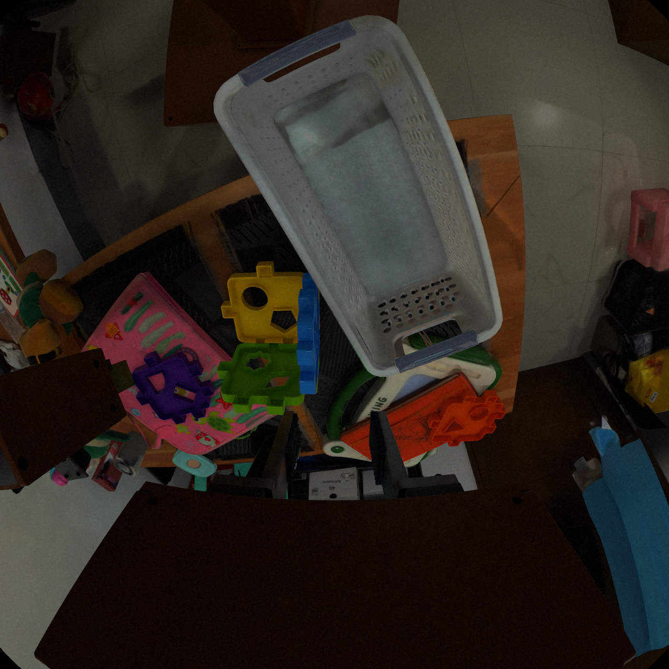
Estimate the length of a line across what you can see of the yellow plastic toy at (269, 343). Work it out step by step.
Real size ≈ 16.3 cm
Edge pixels: (266, 407), (273, 262)
Size in pixels = √((273 - 266)² + (407 - 262)²) = 145 px
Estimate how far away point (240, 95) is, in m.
0.163
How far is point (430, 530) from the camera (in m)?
0.087
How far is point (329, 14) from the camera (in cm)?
46.0
